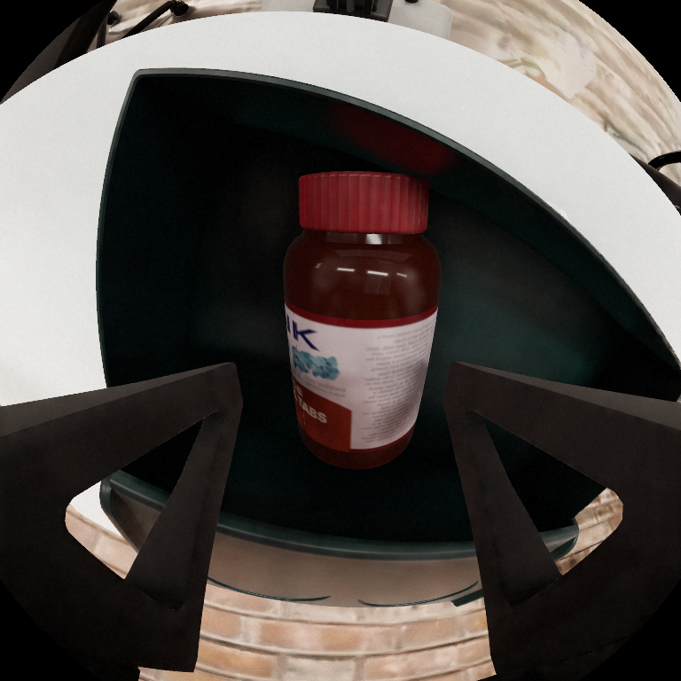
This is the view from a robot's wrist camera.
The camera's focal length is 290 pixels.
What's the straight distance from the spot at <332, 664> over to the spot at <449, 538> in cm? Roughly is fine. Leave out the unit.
42
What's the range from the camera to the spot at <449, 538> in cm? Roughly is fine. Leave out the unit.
12
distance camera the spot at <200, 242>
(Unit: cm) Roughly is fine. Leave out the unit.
10
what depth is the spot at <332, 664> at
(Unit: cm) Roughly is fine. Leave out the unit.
23
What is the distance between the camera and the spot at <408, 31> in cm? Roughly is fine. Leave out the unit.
6
